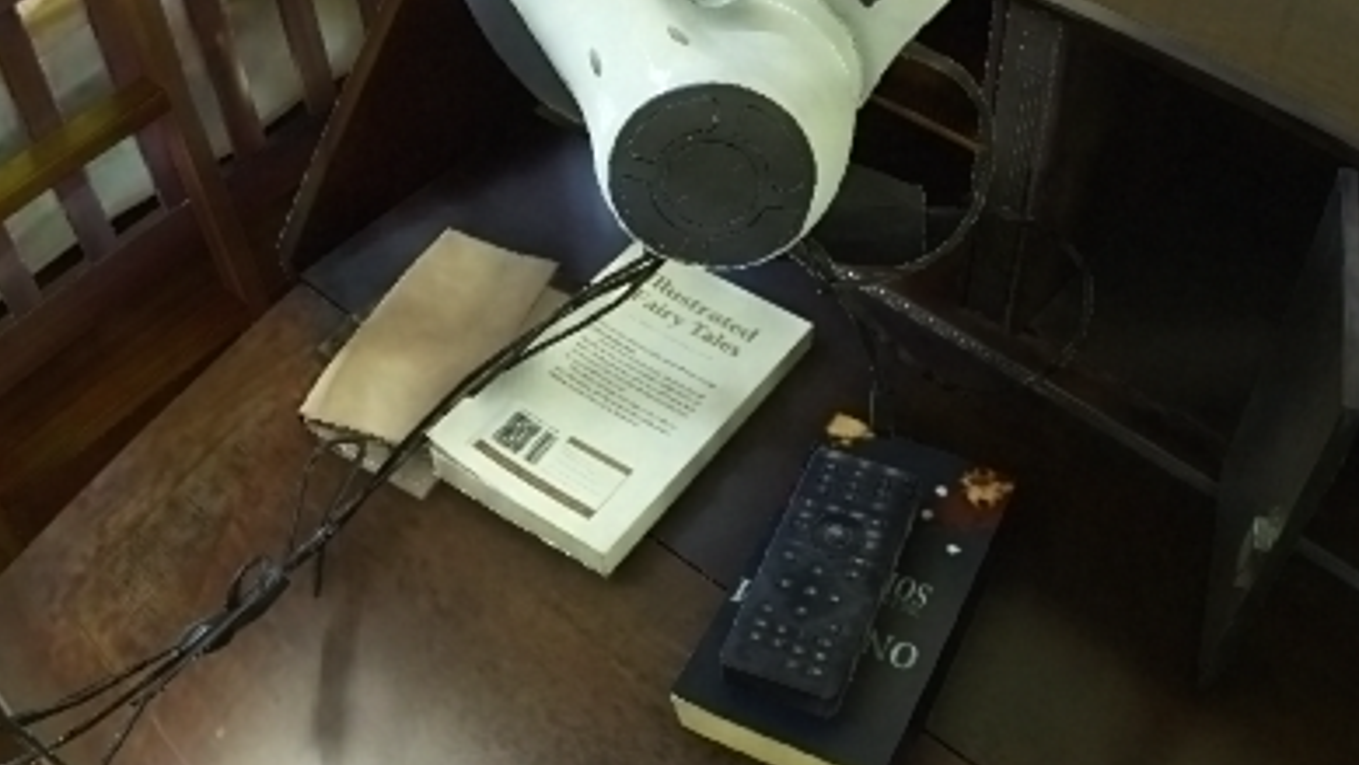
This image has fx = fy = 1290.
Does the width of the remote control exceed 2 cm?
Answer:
Yes.
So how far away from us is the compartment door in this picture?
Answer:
About 51.4 cm.
